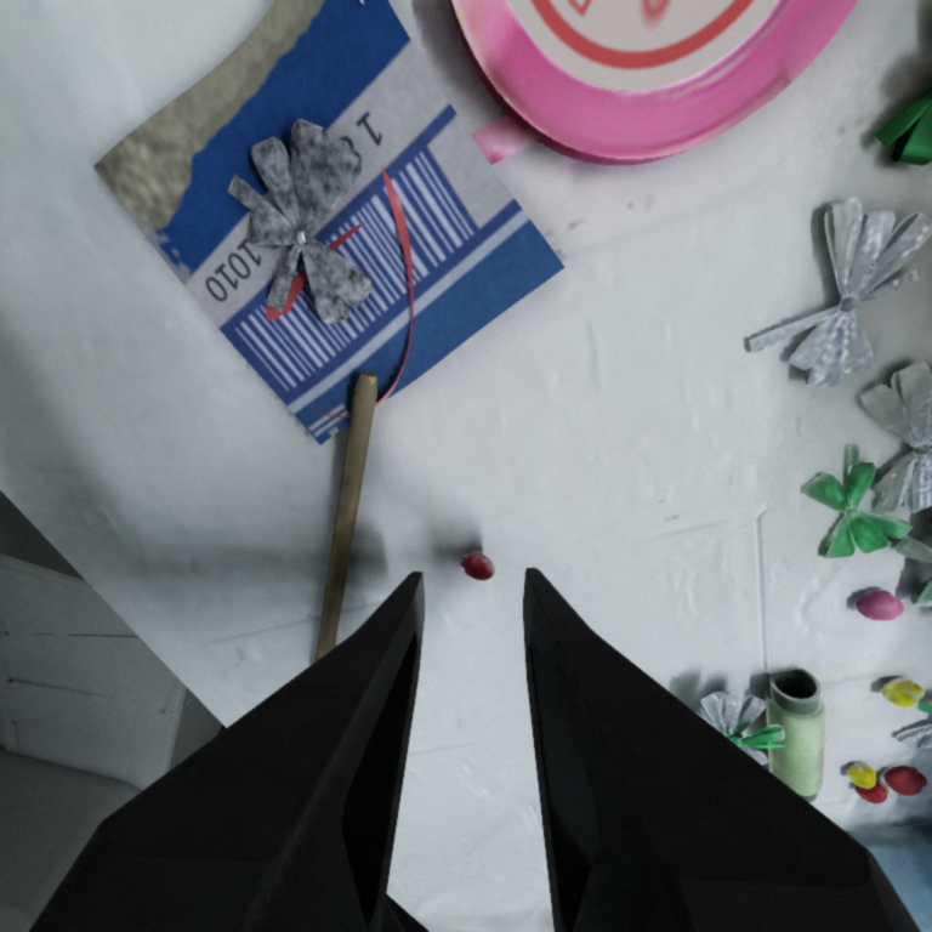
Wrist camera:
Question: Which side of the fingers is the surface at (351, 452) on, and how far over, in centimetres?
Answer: left: 3.1 centimetres

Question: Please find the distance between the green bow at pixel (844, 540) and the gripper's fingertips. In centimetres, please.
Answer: 10.4 centimetres

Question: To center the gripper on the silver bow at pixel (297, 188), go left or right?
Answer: left

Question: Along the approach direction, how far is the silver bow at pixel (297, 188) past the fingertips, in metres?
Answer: 0.009 metres

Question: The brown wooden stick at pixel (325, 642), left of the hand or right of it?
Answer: left

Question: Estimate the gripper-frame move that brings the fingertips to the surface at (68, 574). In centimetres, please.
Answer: left: 30.7 centimetres, down: 14.1 centimetres and forward: 15.6 centimetres

